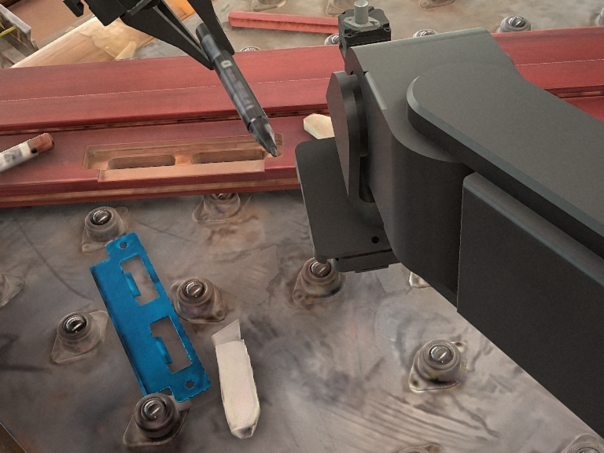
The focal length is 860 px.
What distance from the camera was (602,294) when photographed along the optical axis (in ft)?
0.784

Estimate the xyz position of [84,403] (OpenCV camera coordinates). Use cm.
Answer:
(-13.5, 10.9, 53.2)

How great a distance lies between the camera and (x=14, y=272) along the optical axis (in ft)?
1.973

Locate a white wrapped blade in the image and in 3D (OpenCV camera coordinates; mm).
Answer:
[241, 416], at (-36, 113, 509)

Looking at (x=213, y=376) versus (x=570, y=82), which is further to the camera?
(x=570, y=82)

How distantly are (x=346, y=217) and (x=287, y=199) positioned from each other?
0.637 feet

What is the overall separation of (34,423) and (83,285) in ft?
0.340

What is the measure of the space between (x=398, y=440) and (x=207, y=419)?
0.115m

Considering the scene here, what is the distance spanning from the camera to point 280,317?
562 mm

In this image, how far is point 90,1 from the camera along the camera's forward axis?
52.4cm

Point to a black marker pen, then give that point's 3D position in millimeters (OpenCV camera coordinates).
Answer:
(237,92), at (-42, -86, 553)

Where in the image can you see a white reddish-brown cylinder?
(38, 146)

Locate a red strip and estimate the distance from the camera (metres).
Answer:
(309, 23), 0.745 metres

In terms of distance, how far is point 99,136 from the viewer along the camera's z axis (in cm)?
62.8

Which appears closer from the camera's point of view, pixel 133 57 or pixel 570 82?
pixel 570 82

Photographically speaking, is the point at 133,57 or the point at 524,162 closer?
the point at 524,162

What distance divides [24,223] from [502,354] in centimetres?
35.2

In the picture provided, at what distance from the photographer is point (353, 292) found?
0.570 m

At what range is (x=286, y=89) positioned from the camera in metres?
0.630

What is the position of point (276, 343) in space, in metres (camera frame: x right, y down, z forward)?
(-0.016, 0.075, 0.549)

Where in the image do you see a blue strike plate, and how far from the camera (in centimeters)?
[124, 319], 56.6 centimeters

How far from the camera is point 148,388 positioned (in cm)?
53.1
